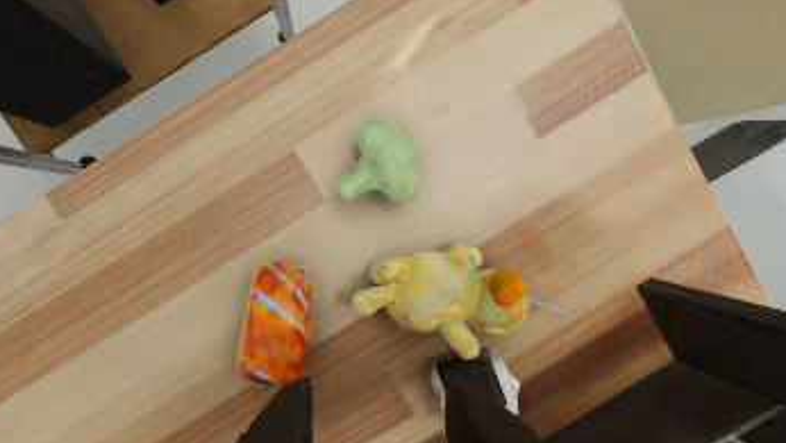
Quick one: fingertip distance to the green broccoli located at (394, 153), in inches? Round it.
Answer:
4 in.
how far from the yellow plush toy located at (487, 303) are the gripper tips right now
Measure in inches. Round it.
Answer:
3 in.
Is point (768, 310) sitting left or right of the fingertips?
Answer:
Right.
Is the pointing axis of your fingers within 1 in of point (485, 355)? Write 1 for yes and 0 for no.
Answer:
0
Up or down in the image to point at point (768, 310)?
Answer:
Up.
